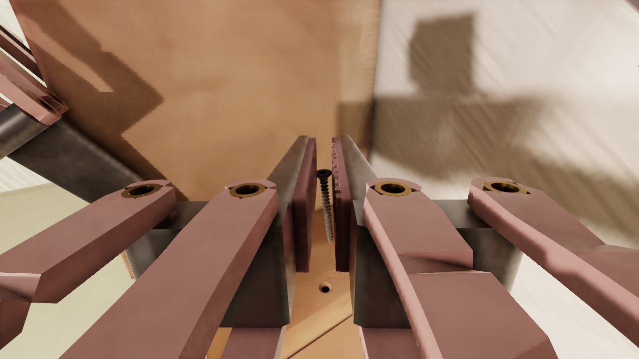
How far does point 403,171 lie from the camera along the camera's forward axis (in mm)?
197

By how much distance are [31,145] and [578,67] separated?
215mm

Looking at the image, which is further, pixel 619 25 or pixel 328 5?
pixel 328 5

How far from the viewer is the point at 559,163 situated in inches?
4.75

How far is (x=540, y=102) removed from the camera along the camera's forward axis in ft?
0.395

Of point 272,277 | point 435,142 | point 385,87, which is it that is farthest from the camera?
point 385,87

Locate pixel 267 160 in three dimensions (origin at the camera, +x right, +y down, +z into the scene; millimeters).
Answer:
(-33, -12, 170)

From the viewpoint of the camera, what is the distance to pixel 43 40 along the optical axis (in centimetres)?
9.8

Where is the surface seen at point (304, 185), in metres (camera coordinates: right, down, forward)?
(-0.003, 0.001, 0.061)

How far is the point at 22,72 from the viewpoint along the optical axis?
0.093 m

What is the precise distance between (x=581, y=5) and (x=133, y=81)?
0.186 meters

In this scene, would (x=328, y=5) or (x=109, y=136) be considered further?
(x=328, y=5)

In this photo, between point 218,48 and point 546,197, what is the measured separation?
141mm

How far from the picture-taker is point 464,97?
0.148 m

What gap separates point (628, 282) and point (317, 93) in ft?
0.540

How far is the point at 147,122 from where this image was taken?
126mm

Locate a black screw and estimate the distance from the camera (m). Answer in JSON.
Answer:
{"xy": [326, 172], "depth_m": 0.106}

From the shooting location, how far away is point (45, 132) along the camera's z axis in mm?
99
